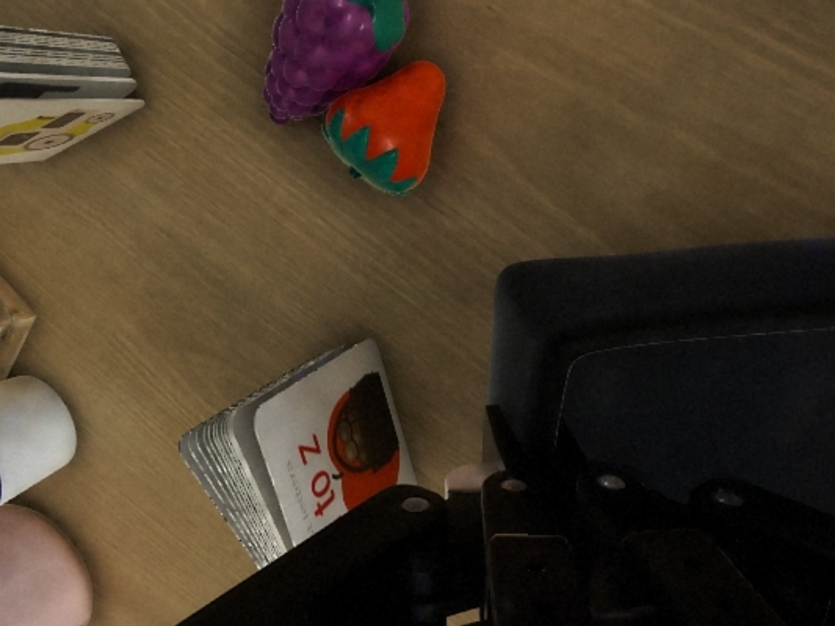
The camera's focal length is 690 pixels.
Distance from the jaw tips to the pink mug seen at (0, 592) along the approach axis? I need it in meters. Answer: 0.203
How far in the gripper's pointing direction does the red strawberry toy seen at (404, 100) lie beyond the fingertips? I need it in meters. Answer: 0.125
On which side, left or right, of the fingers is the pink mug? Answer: left
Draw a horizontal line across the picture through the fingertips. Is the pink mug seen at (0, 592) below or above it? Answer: below
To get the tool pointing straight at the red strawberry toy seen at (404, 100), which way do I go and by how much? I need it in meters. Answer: left by 0.027 and up by 0.081
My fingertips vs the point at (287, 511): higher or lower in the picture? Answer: higher
